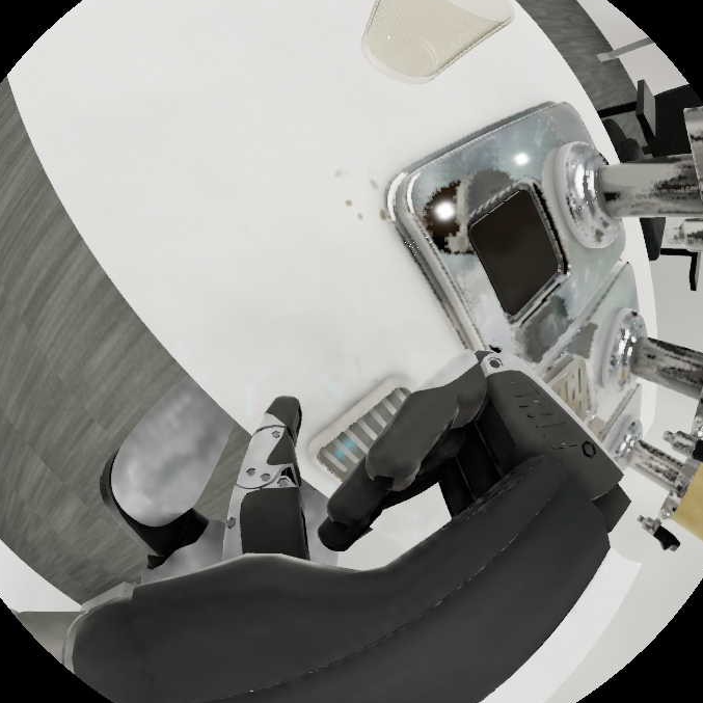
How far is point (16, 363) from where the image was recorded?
2.078ft

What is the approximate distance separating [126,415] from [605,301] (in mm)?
1270

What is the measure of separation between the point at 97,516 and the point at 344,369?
155.8 centimetres

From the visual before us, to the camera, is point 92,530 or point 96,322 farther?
point 92,530

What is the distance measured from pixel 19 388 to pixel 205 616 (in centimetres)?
150.0

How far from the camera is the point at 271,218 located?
178mm

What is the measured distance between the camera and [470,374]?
6.7 centimetres

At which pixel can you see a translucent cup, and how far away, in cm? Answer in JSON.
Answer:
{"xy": [407, 36], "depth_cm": 11.1}

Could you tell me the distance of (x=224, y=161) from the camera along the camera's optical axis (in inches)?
6.25

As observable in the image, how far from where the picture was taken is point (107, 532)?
900 millimetres

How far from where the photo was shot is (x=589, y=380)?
28.9cm

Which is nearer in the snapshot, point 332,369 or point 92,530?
point 332,369

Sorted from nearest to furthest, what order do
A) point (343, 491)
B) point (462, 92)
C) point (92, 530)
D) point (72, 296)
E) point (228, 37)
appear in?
point (343, 491) → point (228, 37) → point (462, 92) → point (72, 296) → point (92, 530)

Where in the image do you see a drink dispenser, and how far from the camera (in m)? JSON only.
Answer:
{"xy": [502, 221], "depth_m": 0.204}

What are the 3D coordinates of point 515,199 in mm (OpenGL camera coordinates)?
(141, 127, -202)

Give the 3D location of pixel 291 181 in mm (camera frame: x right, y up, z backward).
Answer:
(-40, 115, -174)

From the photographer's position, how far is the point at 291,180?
174 mm

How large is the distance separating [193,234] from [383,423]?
0.202m

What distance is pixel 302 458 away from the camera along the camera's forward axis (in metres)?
0.228
